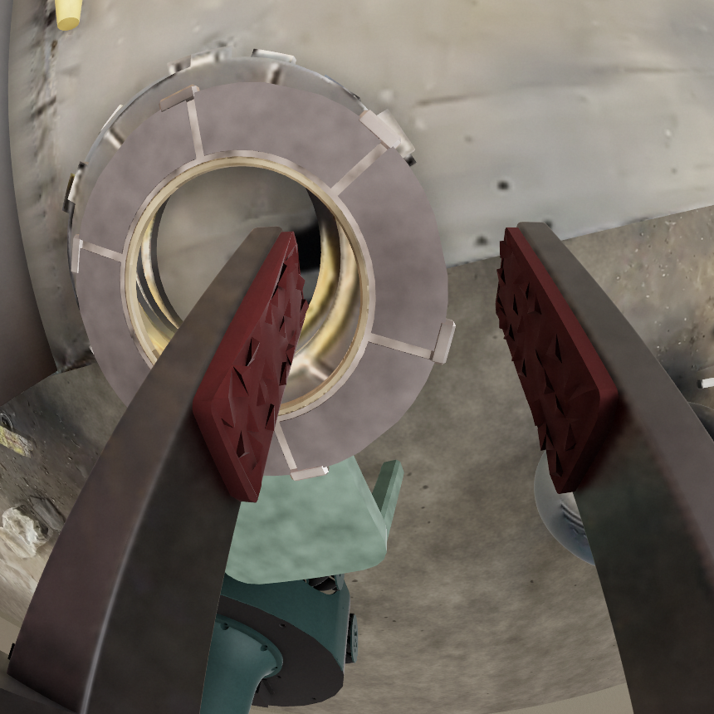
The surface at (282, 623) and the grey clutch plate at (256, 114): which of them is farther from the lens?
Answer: the surface at (282, 623)
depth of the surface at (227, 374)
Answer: 4.1 cm
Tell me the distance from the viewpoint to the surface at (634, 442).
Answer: 3.0 cm
